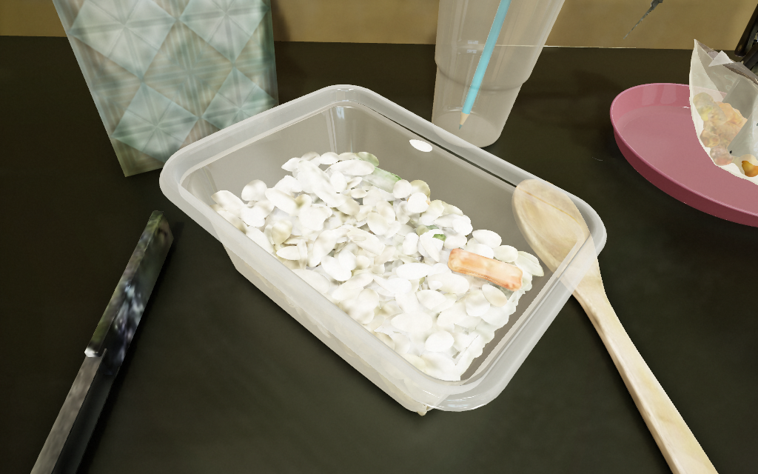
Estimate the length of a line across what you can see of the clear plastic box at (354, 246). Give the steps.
True size ≈ 13.2 cm
Opposite edges: (300, 323), (440, 128)
Apparent size = √((440 - 300)² + (323 - 128)²) = 240 px
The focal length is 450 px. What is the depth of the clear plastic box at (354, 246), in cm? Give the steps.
Depth = focal length × true size / apparent size = 450 × 13.2 / 240 = 24.8 cm
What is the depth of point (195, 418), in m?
0.200
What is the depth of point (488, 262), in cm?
23.1
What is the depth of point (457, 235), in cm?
24.3
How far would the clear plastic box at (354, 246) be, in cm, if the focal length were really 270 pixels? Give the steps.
Depth = focal length × true size / apparent size = 270 × 13.2 / 240 = 14.8 cm
